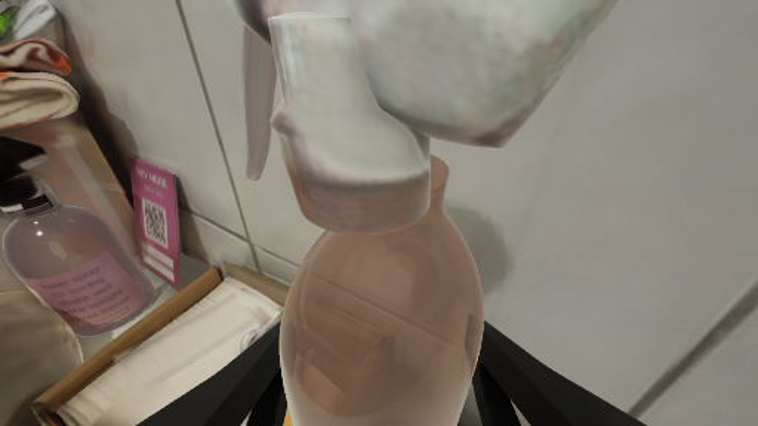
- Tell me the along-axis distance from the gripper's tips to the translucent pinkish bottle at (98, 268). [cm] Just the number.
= 20
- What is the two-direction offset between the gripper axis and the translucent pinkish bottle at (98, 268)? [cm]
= left: 29 and down: 10
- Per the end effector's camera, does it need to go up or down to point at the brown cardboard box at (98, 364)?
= down
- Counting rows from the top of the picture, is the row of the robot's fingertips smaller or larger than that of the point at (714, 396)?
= smaller
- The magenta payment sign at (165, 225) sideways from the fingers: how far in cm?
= left: 26
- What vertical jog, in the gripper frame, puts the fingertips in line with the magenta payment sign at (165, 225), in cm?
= down: 8
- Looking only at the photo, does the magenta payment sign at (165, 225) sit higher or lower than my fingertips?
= higher
